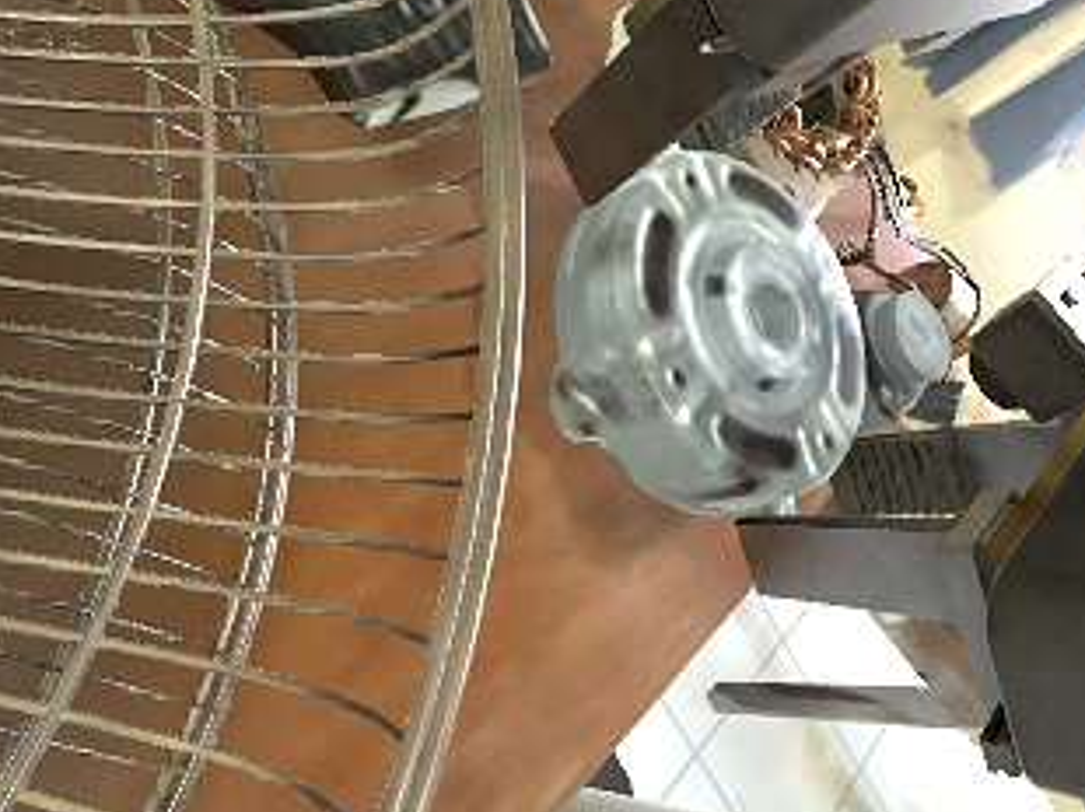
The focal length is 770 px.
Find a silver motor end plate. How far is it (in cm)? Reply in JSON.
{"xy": [736, 299], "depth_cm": 20.2}
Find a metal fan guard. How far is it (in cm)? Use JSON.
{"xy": [467, 554], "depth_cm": 10.3}
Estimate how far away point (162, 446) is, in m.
0.116
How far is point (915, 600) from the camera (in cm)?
17.9
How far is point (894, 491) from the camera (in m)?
0.229
